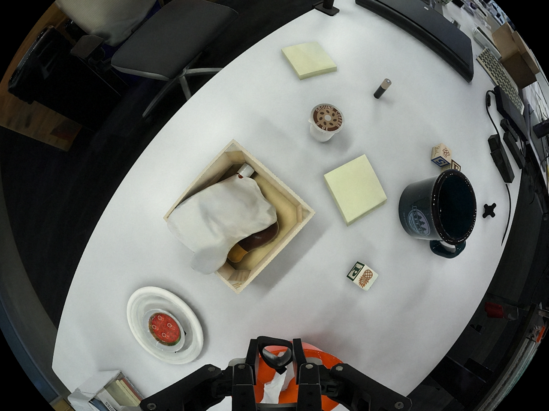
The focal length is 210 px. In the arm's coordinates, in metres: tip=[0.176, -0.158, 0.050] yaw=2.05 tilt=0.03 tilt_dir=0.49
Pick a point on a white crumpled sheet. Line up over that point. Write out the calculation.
White crumpled sheet: pixel (215, 216)
Spot straight below the gripper: (275, 294)
Gap right in the image: about -0.072 m
Gap up in the image: about 0.114 m
Image right, in the arm's axes = (cos(yaw), sin(yaw)) = (cos(2.05), sin(2.05)) = (-0.461, 0.887)
Image up, in the arm's axes = (-sin(yaw), cos(yaw)) = (-0.887, -0.461)
Move = gap right * image right + gap up * image up = -0.072 * (-0.461, 0.887) + 0.114 * (-0.887, -0.461) = (-0.068, -0.116) m
Target = tip + move = (0.176, -0.158) + (-0.068, -0.116) = (0.108, -0.274) m
Length of the move = sqrt((-0.068)^2 + (-0.116)^2) = 0.134 m
Already lined up (within 0.02 m)? 0.134 >= 0.02, so no
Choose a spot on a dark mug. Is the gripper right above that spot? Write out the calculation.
Dark mug: pixel (430, 215)
Spot straight below the gripper: (275, 294)
Gap right in the image: about 0.196 m
Gap up in the image: about 0.111 m
Image right, in the arm's axes = (cos(yaw), sin(yaw)) = (cos(2.05), sin(2.05)) = (-0.461, 0.887)
Image up, in the arm's axes = (-sin(yaw), cos(yaw)) = (-0.887, -0.461)
Move = gap right * image right + gap up * image up = 0.196 * (-0.461, 0.887) + 0.111 * (-0.887, -0.461) = (-0.189, 0.123) m
Target = tip + move = (0.176, -0.158) + (-0.189, 0.123) = (-0.013, -0.035) m
Length of the move = sqrt((-0.189)^2 + 0.123^2) = 0.225 m
Lined up (within 0.02 m)? 0.225 >= 0.02, so no
